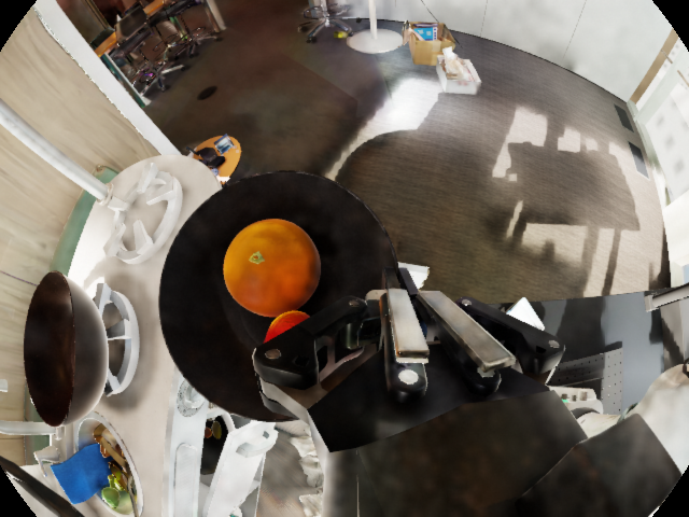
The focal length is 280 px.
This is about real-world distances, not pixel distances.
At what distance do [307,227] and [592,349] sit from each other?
28.26 inches

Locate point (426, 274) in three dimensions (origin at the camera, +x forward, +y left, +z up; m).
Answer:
(0.322, -0.099, -0.019)

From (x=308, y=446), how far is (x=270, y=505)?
0.27 m

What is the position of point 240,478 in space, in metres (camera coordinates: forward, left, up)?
(0.341, 0.176, -0.372)

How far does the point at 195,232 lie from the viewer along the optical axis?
0.20m

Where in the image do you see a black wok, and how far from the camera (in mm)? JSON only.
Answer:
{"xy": [60, 340], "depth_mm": 214}

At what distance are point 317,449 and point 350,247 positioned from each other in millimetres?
165

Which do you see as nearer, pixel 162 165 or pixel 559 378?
pixel 162 165

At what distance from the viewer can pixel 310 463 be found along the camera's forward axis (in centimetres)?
49.8

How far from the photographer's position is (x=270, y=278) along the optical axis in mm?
178

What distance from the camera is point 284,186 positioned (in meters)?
0.21

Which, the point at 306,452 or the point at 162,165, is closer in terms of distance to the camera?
the point at 162,165

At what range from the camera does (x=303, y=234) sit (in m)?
0.20

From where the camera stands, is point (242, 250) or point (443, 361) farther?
point (242, 250)

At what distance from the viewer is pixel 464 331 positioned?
86mm

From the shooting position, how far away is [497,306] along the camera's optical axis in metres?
0.53

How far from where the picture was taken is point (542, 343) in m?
0.09

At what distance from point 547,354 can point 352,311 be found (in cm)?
8.4
